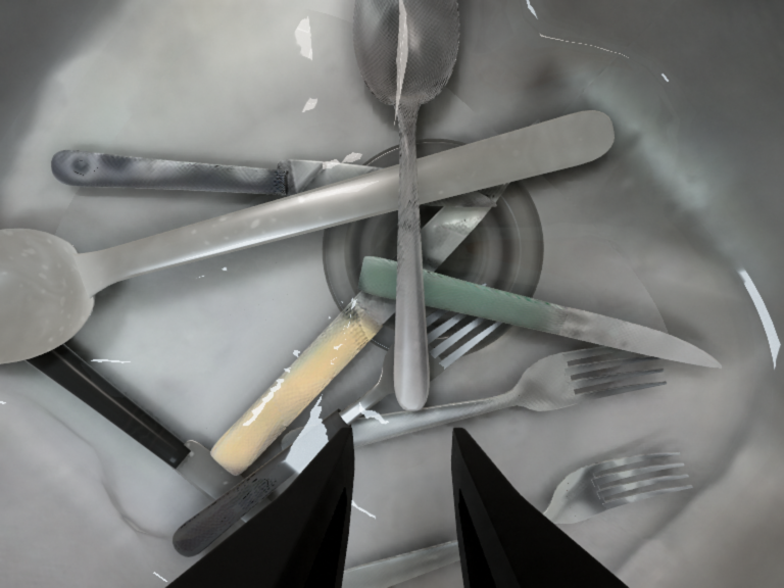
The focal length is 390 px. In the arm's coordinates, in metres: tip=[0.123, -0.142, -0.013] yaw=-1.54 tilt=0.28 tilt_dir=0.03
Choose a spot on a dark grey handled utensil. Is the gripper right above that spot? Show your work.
Dark grey handled utensil: pixel (201, 544)
Spot straight below the gripper: (403, 386)
Gap right in the picture ≈ -0.090 m
Gap up in the picture ≈ -0.076 m
Picture right, in the arm's axes = (cos(yaw), sin(yaw)) = (cos(-1.54), sin(-1.54)) = (0.031, -1.000)
Picture up, in the arm's axes = (-sin(yaw), cos(yaw)) = (1.000, 0.031)
Move = gap right * picture right + gap up * picture up = -0.090 * (0.031, -1.000) + (-0.076) * (1.000, 0.031) = (-0.079, 0.088) m
Target = tip + move = (0.123, -0.142) + (-0.079, 0.088) = (0.044, -0.054) m
Length of the move = sqrt((-0.079)^2 + 0.088^2) = 0.118 m
Lined up (within 0.02 m)? 0.118 >= 0.02, so no
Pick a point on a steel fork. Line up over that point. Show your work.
Steel fork: pixel (419, 564)
Spot straight below the gripper: (403, 386)
Gap right in the picture ≈ 0.006 m
Gap up in the picture ≈ -0.093 m
Picture right, in the arm's axes = (cos(yaw), sin(yaw)) = (cos(-1.54), sin(-1.54)) = (0.031, -1.000)
Picture up, in the arm's axes = (-sin(yaw), cos(yaw)) = (1.000, 0.031)
Move = gap right * picture right + gap up * picture up = 0.006 * (0.031, -1.000) + (-0.093) * (1.000, 0.031) = (-0.093, -0.009) m
Target = tip + move = (0.123, -0.142) + (-0.093, -0.009) = (0.030, -0.151) m
Length of the move = sqrt((-0.093)^2 + (-0.009)^2) = 0.093 m
Lined up before the move (within 0.02 m)? 0.093 >= 0.02, so no
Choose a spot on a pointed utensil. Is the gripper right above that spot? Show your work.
Pointed utensil: pixel (642, 336)
Spot straight below the gripper: (403, 386)
Gap right in the picture ≈ 0.097 m
Gap up in the picture ≈ 0.017 m
Picture right, in the arm's axes = (cos(yaw), sin(yaw)) = (cos(-1.54), sin(-1.54)) = (0.031, -1.000)
Picture up, in the arm's axes = (-sin(yaw), cos(yaw)) = (1.000, 0.031)
Move = gap right * picture right + gap up * picture up = 0.097 * (0.031, -1.000) + 0.017 * (1.000, 0.031) = (0.020, -0.096) m
Target = tip + move = (0.123, -0.142) + (0.020, -0.096) = (0.143, -0.238) m
Length of the move = sqrt(0.020^2 + (-0.096)^2) = 0.098 m
Lined up (within 0.02 m)? 0.098 >= 0.02, so no
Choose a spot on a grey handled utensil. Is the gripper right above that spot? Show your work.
Grey handled utensil: pixel (86, 166)
Spot straight below the gripper: (403, 386)
Gap right in the picture ≈ -0.131 m
Gap up in the picture ≈ 0.088 m
Picture right, in the arm's axes = (cos(yaw), sin(yaw)) = (cos(-1.54), sin(-1.54)) = (0.031, -1.000)
Picture up, in the arm's axes = (-sin(yaw), cos(yaw)) = (1.000, 0.031)
Move = gap right * picture right + gap up * picture up = -0.131 * (0.031, -1.000) + 0.088 * (1.000, 0.031) = (0.084, 0.134) m
Target = tip + move = (0.123, -0.142) + (0.084, 0.134) = (0.207, -0.008) m
Length of the move = sqrt(0.084^2 + 0.134^2) = 0.158 m
Lined up (within 0.02 m)? 0.158 >= 0.02, so no
